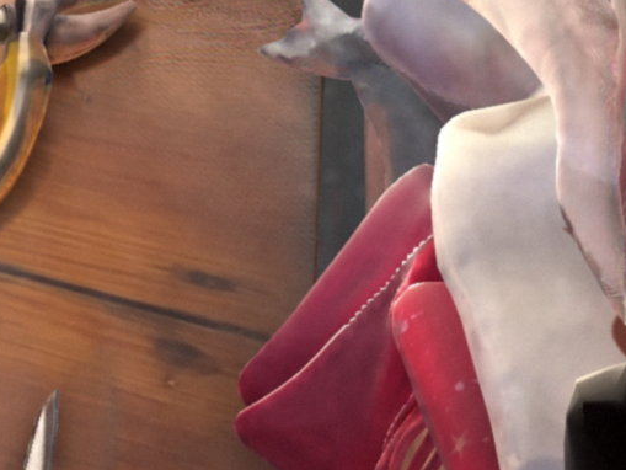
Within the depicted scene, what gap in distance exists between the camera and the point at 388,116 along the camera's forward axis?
102.7 cm

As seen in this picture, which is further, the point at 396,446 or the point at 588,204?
the point at 396,446

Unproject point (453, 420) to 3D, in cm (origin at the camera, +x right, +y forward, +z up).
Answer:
(4.1, 82.9, -5.4)

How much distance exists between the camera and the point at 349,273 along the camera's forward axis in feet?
3.177

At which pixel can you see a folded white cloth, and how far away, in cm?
(552, 209), 84.5 cm

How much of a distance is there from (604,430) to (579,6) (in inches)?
7.91

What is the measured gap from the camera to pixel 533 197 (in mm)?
849

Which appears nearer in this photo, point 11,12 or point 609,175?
point 609,175

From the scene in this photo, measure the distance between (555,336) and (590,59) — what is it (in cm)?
8.3

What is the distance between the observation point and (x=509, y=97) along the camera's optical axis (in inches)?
35.93

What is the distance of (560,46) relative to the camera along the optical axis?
2.587 feet

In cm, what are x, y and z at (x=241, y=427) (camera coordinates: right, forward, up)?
(-2.4, 98.0, -6.6)

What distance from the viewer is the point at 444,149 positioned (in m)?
0.875

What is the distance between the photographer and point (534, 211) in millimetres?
845

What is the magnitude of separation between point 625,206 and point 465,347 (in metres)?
0.111

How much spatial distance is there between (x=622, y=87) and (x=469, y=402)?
11.3cm

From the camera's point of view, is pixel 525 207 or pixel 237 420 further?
pixel 237 420

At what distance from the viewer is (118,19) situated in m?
1.182
